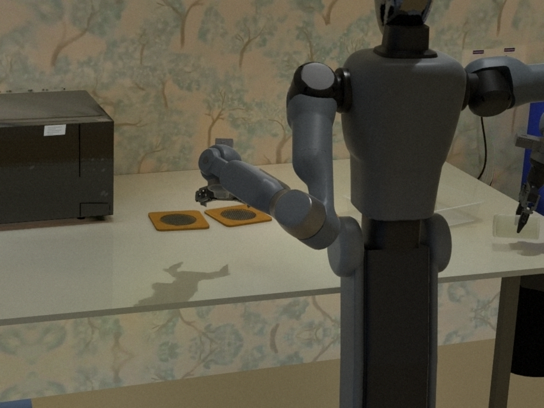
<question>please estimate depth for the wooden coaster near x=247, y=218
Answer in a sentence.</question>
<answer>Measured from the camera, the wooden coaster near x=247, y=218 is 3.78 metres away.</answer>
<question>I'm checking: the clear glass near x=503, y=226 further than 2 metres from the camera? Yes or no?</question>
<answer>Yes</answer>
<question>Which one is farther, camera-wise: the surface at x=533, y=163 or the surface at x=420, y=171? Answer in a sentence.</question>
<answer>In terms of distance to the camera, between the surface at x=533, y=163 and the surface at x=420, y=171 the larger belongs to the surface at x=533, y=163.</answer>
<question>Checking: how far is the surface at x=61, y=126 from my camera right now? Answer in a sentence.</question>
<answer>Measured from the camera, the surface at x=61, y=126 is 3.57 metres away.</answer>
